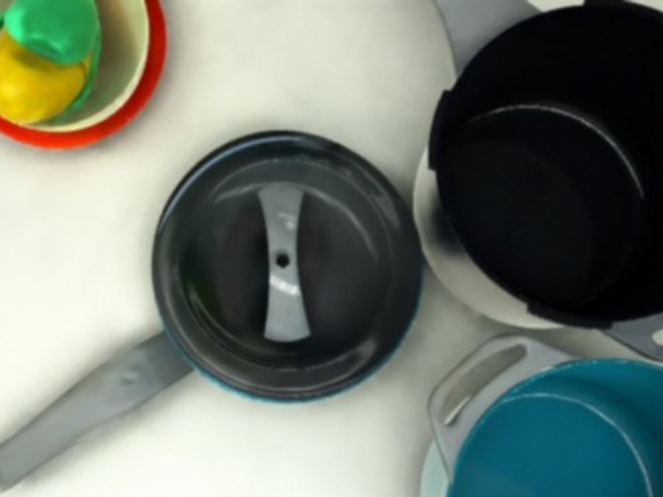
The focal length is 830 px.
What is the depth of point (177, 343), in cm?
34.0
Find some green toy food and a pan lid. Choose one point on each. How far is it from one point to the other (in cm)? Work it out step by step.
Green toy food: at (59, 35), depth ≈ 32.2 cm
Pan lid: at (265, 274), depth ≈ 34.4 cm
Gap across the image ≈ 12.2 cm
Depth gap = 34.4 − 32.2 = 2.2 cm
Straight-line distance = √(gap across the image² + depth gap²) = √(12.2² + 2.2²) = 12.4 cm
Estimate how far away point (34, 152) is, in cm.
38.0
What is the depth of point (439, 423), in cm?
28.3
